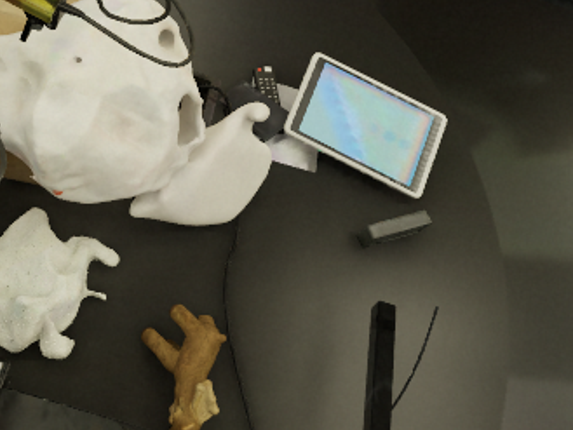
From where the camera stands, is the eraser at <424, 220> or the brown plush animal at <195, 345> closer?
brown plush animal

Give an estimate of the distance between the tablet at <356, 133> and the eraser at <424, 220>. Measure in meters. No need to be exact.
0.2

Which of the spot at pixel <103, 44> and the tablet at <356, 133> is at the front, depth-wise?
spot at pixel <103, 44>

